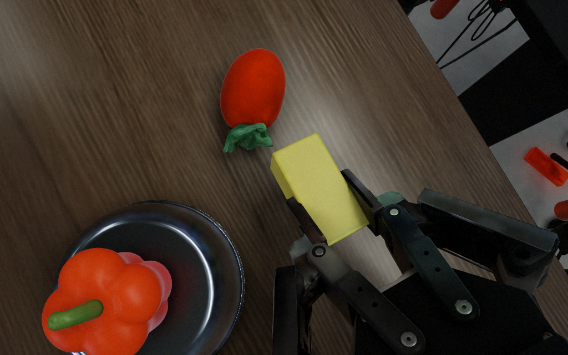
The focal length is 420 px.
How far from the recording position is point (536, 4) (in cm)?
32.1

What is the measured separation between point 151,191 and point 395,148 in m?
0.18

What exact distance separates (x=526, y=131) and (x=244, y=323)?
42.86 inches

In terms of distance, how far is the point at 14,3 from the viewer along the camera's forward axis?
1.004ft

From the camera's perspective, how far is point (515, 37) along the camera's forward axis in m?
1.16

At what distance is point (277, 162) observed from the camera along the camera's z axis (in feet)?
0.76

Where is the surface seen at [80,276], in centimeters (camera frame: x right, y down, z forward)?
(-8.4, 4.1, 17.2)

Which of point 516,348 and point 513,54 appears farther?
point 513,54

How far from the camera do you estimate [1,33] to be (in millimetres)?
300

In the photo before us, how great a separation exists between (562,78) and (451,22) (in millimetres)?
933

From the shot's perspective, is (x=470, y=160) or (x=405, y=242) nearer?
(x=405, y=242)

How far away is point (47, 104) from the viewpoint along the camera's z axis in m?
0.29

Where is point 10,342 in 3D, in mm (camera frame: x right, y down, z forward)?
(-171, 103, 261)

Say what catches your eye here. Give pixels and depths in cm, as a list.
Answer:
- yellow block (293,167): 23.1 cm
- orange red bell pepper (85,316): 16.1 cm
- red tomato (257,72): 26.4 cm

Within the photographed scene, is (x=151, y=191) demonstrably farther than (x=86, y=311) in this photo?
Yes

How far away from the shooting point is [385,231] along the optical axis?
0.689 ft

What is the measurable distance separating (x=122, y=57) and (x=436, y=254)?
0.833ft

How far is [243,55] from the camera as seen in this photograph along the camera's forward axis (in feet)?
0.90
